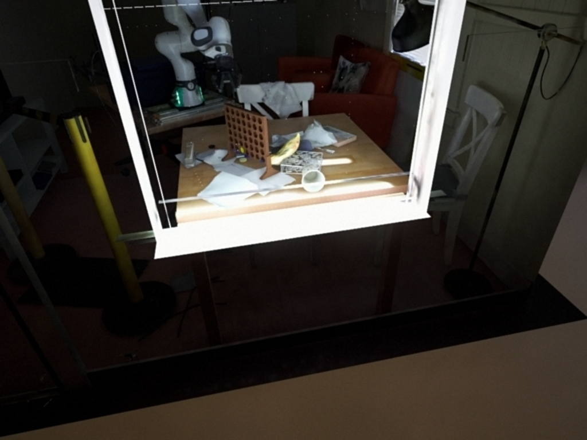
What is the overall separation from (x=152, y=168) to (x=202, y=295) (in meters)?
2.123

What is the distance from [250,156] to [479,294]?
135.4cm

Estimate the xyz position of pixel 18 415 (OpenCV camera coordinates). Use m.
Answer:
(-1.090, 0.774, 1.528)

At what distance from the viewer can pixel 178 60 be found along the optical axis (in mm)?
2105

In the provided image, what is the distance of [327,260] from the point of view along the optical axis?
2275mm

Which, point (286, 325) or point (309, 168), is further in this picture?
point (286, 325)

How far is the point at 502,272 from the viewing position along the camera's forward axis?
2.079m

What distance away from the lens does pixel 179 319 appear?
192.4cm

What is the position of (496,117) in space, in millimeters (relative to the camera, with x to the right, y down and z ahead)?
(886, -446, 1683)

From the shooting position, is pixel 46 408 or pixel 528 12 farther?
pixel 528 12

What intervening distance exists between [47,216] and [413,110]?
269.0 cm

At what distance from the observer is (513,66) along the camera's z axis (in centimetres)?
182.1

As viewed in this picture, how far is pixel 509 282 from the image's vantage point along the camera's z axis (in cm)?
203.1

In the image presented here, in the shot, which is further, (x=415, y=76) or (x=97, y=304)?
(x=415, y=76)

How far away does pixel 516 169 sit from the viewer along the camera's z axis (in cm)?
189.5

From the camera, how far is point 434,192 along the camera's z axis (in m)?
1.487

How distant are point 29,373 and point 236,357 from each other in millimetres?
900
